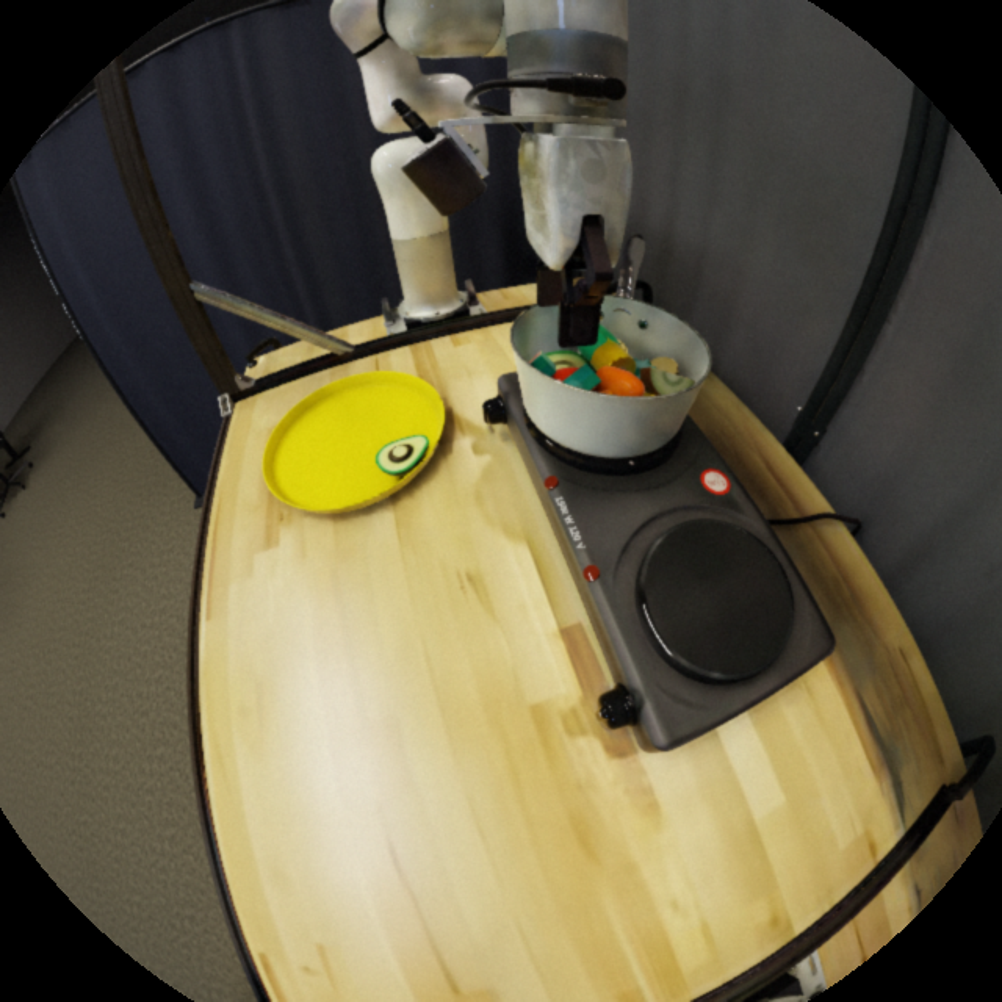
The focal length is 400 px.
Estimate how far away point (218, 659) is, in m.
0.33
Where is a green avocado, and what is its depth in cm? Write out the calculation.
Pixel: (406, 457)
Endpoints: (377, 465), (427, 448)
Span in pixels = sqrt((427 - 377)**2 + (465 - 448)**2) = 53 px
Actual span ~ 5.8 cm
Depth = focal length * actual span / span in pixels = 400 * 5.8 / 53 = 43.8 cm
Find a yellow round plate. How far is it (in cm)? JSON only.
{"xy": [349, 434], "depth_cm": 50.4}
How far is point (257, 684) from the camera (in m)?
0.31
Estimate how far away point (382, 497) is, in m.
0.43
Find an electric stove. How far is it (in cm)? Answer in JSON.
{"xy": [655, 569], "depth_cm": 28.8}
